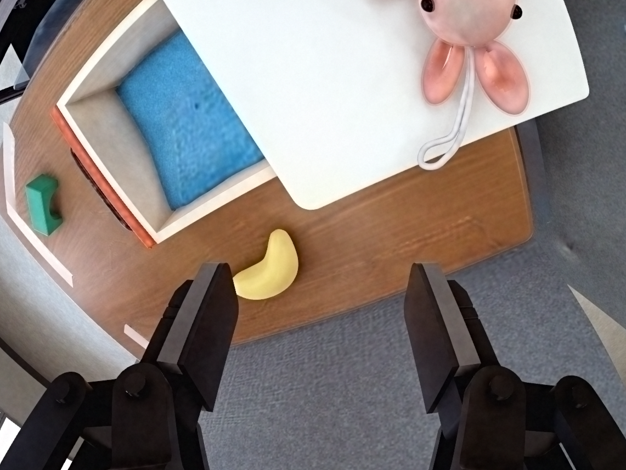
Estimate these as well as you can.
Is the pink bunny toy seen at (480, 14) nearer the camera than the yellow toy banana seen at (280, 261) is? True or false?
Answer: true
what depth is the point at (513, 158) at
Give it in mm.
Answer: ~213 mm
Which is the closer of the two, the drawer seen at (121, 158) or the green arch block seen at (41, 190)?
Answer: the drawer
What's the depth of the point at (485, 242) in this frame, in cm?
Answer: ~26.0 cm
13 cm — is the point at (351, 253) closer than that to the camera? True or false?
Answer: false
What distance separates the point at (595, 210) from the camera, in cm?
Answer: ~22.7 cm
